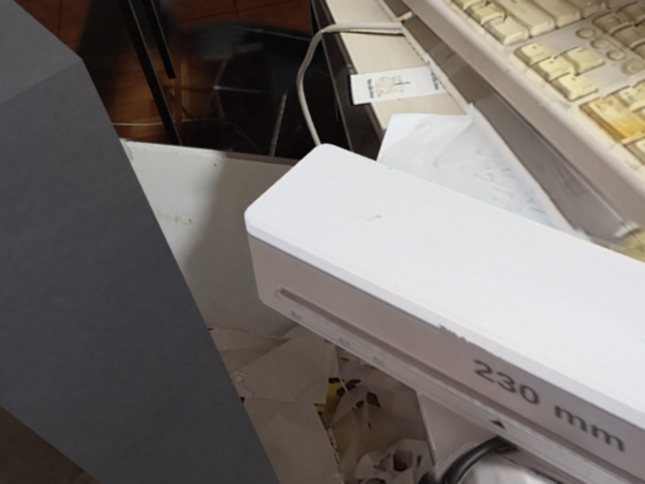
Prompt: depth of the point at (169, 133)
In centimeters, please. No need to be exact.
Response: 135 cm.

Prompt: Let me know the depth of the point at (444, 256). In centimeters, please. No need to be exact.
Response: 26 cm.

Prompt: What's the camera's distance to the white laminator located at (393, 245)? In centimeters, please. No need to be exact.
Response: 27 cm.

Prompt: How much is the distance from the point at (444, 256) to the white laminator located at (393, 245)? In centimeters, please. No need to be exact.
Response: 2 cm.

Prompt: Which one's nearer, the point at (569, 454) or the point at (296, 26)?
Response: The point at (569, 454).

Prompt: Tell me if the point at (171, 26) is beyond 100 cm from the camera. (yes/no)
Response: Yes.

